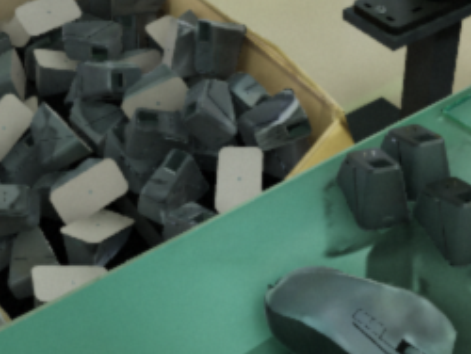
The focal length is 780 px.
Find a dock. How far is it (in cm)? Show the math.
Pixel: (366, 198)
Endpoints: (362, 148), (381, 229)
Span in the image = √((381 - 362)² + (229 - 148)²) = 83 px
Physical span ≈ 6.4 cm
Depth = focal length · physical span / span in the image = 780 · 6.4 / 83 = 60.1 cm
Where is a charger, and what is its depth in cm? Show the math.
Pixel: (25, 255)
Endpoints: (9, 273), (51, 250)
Span in the image = √((51 - 9)² + (273 - 250)²) = 48 px
Physical span ≈ 4.1 cm
Depth = focal length · physical span / span in the image = 780 · 4.1 / 48 = 66.6 cm
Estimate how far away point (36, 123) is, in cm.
79.2
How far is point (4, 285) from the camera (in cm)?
71.7
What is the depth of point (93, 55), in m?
0.879
